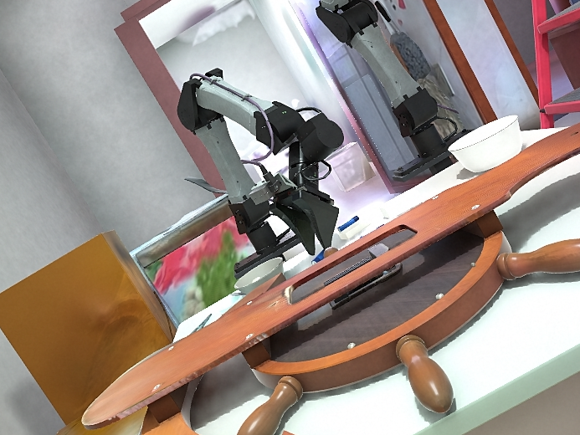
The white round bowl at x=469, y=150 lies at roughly 88 centimeters from the camera.
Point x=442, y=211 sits 60 centimeters from the camera.
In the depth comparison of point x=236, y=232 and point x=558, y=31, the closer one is point x=236, y=232.
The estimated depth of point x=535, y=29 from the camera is 163 centimeters.
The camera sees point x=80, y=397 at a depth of 149 centimeters.
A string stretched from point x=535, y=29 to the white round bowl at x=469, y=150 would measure 101 centimeters.
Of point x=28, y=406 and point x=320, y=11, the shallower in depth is point x=320, y=11.
